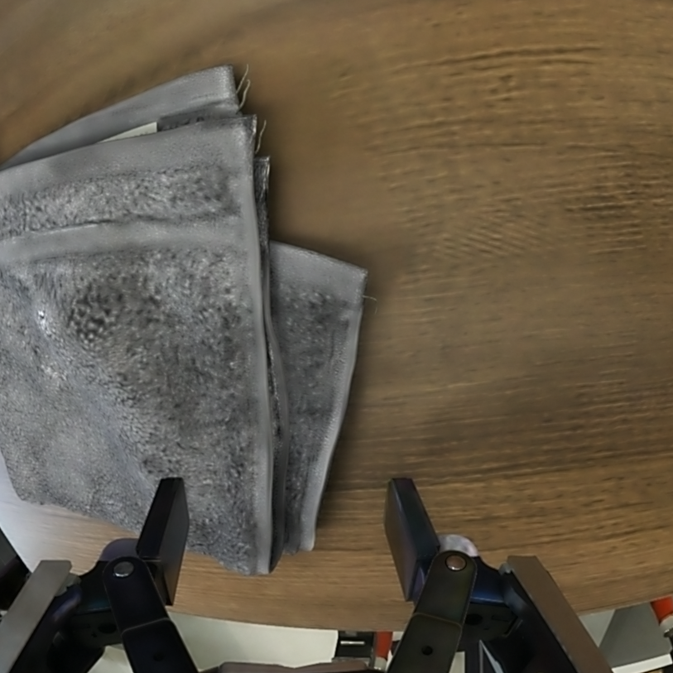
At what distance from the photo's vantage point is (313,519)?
154 millimetres

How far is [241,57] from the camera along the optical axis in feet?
0.402

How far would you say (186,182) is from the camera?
0.120 metres

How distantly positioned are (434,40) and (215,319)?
116 millimetres

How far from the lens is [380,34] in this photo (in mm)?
115

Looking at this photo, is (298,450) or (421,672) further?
(298,450)

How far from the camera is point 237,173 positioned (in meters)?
0.120

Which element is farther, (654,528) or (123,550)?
(654,528)

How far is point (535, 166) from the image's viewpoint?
0.121 metres

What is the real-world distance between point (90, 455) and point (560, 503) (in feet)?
0.683

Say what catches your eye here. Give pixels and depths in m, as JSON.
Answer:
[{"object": "grey towel", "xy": [112, 243], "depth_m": 0.126}]

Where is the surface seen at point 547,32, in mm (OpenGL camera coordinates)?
(70, 99, -105)

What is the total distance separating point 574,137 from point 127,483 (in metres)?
0.216

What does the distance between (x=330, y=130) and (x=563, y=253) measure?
0.276 ft

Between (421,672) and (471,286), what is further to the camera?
(471,286)

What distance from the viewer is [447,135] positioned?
0.404ft

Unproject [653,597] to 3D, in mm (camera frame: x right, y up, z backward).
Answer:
(187, -136, -166)

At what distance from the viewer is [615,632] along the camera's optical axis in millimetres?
1083
